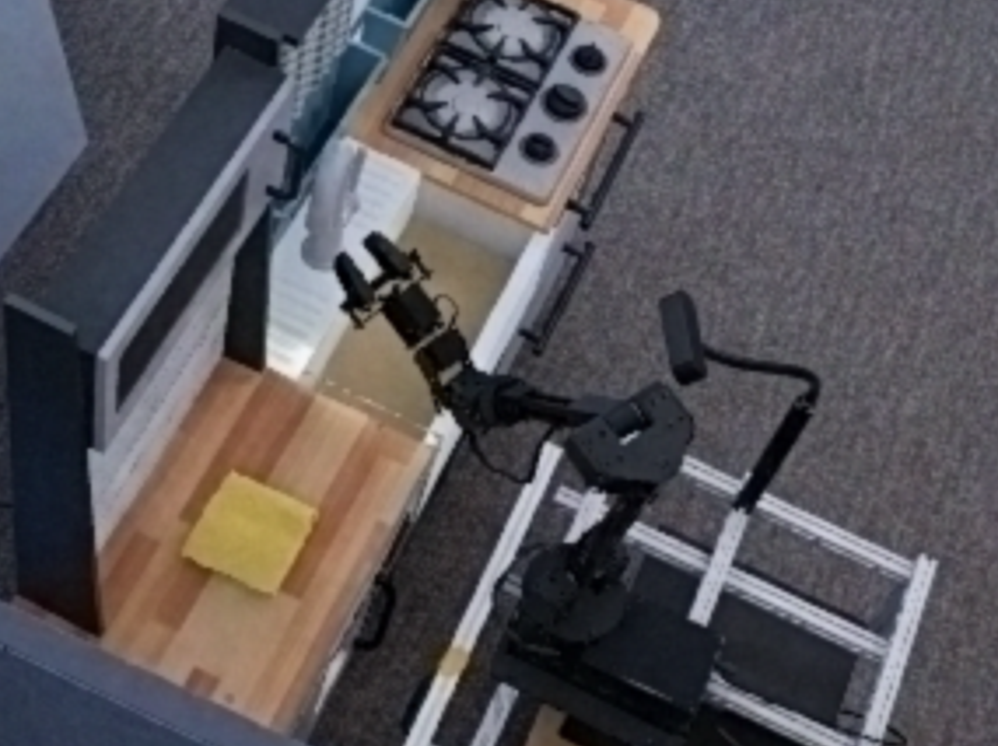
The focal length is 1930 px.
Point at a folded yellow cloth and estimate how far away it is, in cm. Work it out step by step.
Location: (260, 534)
Endpoints: (203, 509), (297, 556)
Span in the image = √((297 − 203)² + (556 − 509)²) = 105 px
Real span ≈ 10.5 cm
Distance = focal length × real span / span in the image = 1930 × 10.5 / 105 = 193.0 cm
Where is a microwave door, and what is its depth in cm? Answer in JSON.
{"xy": [134, 365], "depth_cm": 155.0}
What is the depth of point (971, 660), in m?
2.548
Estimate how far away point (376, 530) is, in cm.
193.9
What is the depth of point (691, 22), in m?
3.145
